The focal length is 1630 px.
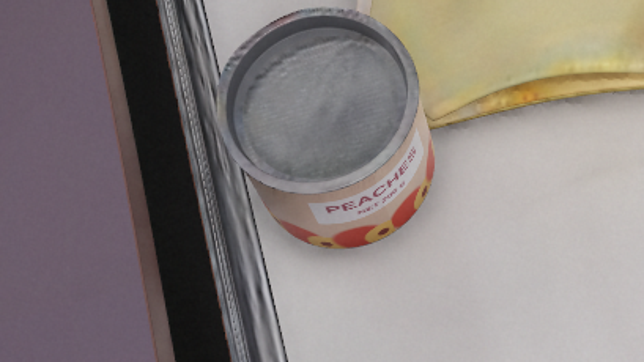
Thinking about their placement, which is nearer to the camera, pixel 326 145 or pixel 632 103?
pixel 326 145

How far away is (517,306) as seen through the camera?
0.541m

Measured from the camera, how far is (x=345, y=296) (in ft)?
1.818

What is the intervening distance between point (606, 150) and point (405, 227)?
7.4cm

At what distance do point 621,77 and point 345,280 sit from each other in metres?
0.118

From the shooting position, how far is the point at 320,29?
0.541 m

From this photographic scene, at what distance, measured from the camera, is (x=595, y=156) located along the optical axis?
55.7 cm

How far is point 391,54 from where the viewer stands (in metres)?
0.531

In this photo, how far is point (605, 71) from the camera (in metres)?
0.553

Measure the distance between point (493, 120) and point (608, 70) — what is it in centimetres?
4.4

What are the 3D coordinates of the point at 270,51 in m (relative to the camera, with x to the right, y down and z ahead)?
(-0.017, -0.043, 0.542)

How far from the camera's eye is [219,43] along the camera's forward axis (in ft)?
1.976

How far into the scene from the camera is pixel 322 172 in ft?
1.706

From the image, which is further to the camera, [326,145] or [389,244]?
[389,244]

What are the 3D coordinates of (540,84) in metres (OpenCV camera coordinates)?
(0.076, -0.034, 0.562)

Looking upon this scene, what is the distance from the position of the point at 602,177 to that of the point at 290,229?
10.8 centimetres

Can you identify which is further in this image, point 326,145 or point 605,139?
point 605,139
